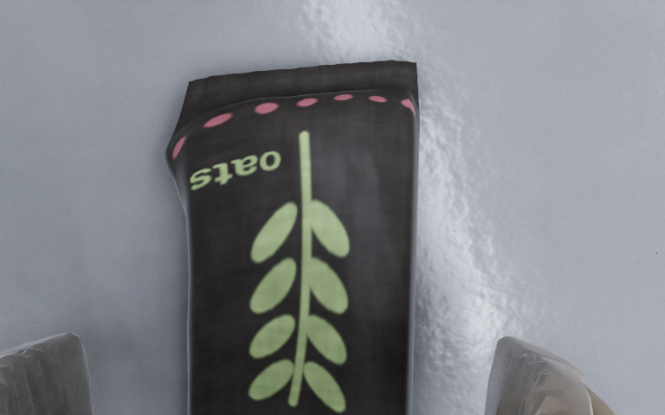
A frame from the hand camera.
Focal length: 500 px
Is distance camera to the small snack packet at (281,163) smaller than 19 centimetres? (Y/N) Y
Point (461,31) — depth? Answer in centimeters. approx. 12.5 centimetres
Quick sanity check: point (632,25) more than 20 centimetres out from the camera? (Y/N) N
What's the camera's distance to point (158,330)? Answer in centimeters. approx. 13.5 centimetres
